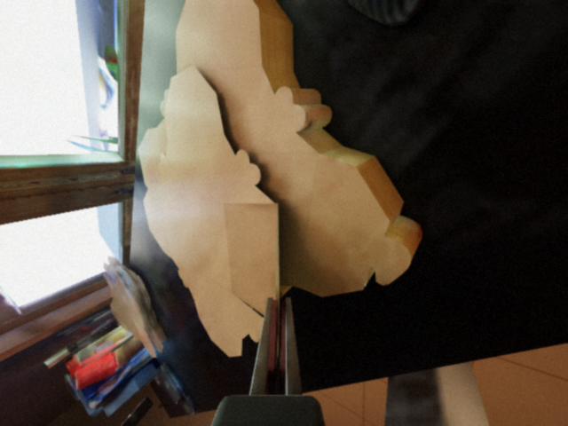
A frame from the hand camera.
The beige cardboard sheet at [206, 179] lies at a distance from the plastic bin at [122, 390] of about 1066 mm.
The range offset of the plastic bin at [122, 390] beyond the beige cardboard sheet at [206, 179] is 526 mm.
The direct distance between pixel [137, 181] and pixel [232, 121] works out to 376 mm.
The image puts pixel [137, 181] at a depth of 422 mm.
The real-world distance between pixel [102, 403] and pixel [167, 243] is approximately 887 mm.
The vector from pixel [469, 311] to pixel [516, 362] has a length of 1462 mm.
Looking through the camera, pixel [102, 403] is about 690 mm away.
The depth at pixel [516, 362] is 939 mm.
